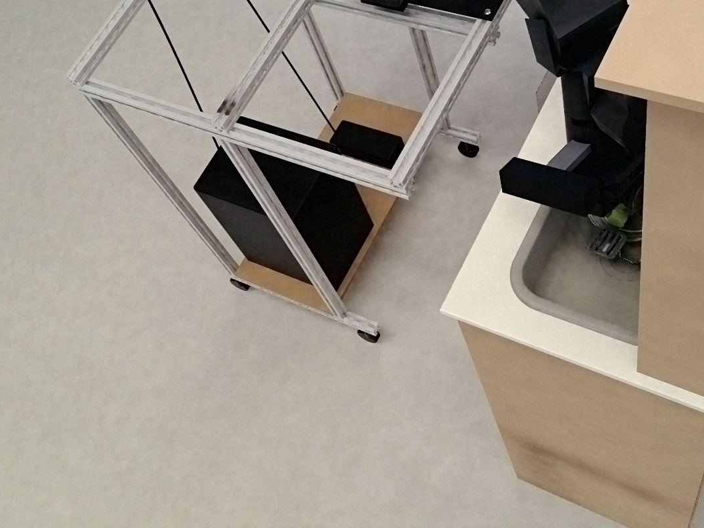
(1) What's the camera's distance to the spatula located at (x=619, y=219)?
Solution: 0.93 metres
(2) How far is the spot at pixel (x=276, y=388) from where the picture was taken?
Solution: 1.68 metres
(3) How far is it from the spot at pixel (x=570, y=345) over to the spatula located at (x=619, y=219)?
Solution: 0.16 metres
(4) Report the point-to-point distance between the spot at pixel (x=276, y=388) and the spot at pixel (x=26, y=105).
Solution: 1.07 metres
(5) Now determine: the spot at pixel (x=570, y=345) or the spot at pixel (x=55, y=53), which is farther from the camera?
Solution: the spot at pixel (x=55, y=53)
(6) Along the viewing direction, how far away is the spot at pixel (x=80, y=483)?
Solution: 1.70 metres
